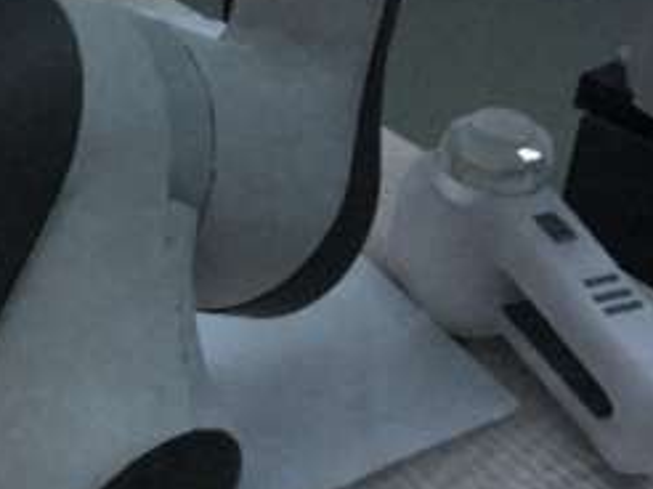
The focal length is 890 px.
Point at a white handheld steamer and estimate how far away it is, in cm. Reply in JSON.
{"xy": [585, 317], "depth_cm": 38.7}
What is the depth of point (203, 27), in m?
0.833
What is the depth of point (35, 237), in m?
0.224
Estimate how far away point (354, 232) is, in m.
0.318
